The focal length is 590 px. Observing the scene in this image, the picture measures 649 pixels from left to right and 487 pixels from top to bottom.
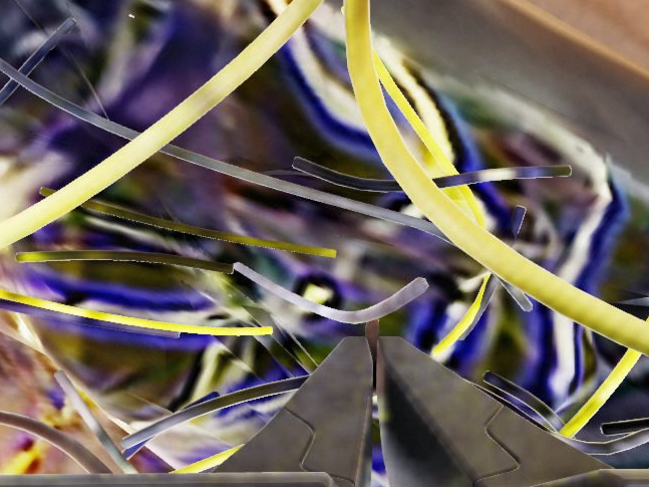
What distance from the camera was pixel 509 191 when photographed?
132 mm

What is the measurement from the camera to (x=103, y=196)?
134mm

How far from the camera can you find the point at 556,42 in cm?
15.9

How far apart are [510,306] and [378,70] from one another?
6.3 centimetres

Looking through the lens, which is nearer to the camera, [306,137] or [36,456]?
[306,137]

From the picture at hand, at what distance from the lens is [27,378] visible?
0.626 ft

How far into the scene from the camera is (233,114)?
135mm

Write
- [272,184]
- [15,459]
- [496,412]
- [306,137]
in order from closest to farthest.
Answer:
[496,412]
[272,184]
[306,137]
[15,459]

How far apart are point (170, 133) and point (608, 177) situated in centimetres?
9.9

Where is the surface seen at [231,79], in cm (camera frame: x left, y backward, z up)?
(1.6, -9.8, 2.7)

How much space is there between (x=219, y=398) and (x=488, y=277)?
0.210 ft

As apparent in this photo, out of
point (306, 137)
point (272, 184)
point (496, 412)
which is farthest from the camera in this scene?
point (306, 137)

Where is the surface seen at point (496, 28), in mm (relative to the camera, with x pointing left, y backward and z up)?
(-44, -153, 55)

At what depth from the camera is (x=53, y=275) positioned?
0.442 ft

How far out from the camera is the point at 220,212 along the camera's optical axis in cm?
13.6

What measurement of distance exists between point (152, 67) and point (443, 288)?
0.271 ft

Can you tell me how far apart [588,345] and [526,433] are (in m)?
0.087

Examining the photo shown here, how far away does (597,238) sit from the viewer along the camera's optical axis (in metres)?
0.140

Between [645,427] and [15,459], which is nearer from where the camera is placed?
[645,427]

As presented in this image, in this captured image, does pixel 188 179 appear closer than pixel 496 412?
No

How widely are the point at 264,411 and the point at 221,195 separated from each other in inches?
2.16

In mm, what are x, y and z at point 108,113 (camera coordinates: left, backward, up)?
(48, -132, 29)

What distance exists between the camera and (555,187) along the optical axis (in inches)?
5.31
